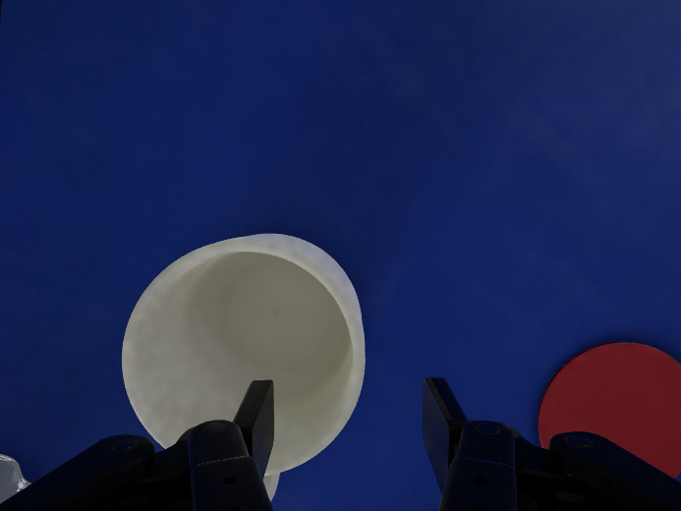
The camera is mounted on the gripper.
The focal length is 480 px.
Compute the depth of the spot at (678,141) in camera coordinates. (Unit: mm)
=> 254 millimetres
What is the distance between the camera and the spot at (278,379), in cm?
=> 25.3 centimetres
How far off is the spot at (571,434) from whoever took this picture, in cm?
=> 10.7 centimetres
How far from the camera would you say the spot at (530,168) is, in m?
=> 0.256 metres
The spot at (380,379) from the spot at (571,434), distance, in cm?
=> 16.3 centimetres
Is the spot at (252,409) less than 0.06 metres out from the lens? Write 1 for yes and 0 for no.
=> 0
